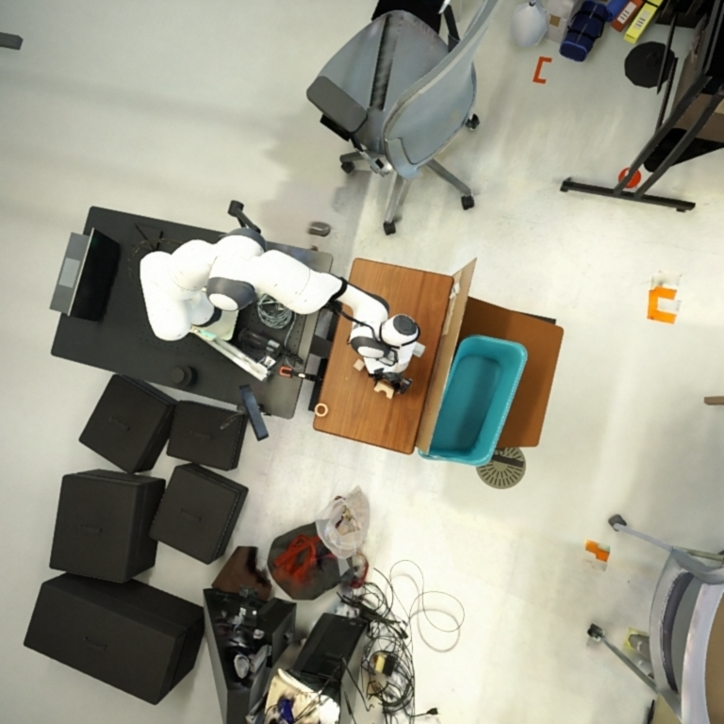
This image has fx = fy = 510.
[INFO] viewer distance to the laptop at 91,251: 1.75 m
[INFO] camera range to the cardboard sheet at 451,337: 1.57 m
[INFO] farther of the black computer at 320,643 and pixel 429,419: The black computer at 320,643
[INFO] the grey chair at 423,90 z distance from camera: 1.40 m
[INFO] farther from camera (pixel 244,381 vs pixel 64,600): Pixel 64,600
